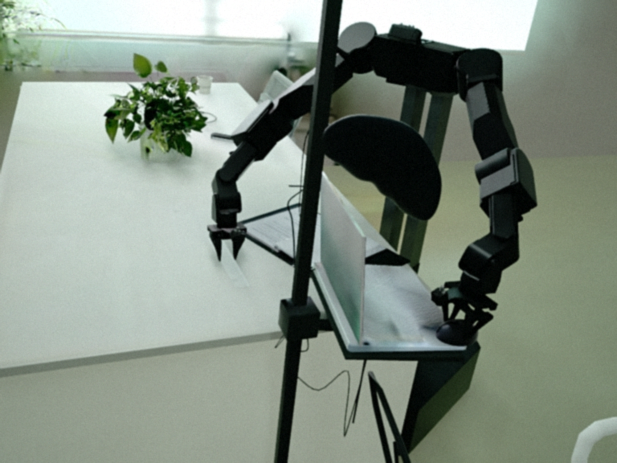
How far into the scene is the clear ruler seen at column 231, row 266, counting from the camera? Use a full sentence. In this image, the depth of the clear ruler seen at column 231, row 266 is roughly 1.73 meters.
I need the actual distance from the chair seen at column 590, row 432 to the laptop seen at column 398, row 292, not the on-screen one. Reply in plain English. Straight-line distance, the chair seen at column 590, row 432 to the laptop seen at column 398, row 292: 0.54 meters.
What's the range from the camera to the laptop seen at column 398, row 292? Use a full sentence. From the lens, the laptop seen at column 398, row 292 is about 1.46 meters away.
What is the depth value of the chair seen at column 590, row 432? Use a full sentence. The distance from the camera to the chair seen at column 590, row 432 is 1.40 meters.
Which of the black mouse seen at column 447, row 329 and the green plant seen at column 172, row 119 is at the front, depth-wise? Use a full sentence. Of the black mouse seen at column 447, row 329 and the green plant seen at column 172, row 119, the lower depth value goes to the black mouse.
